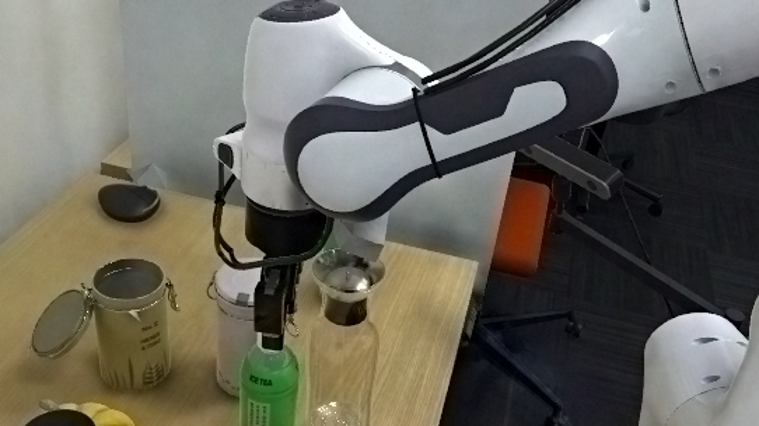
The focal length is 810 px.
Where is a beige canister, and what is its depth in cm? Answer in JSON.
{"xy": [136, 345], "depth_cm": 101.3}
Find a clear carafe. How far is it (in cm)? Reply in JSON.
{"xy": [339, 335], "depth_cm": 92.6}
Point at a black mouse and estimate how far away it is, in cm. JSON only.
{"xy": [116, 198], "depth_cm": 136.2}
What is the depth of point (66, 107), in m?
1.431
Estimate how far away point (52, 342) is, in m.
0.975
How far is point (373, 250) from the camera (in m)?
0.734
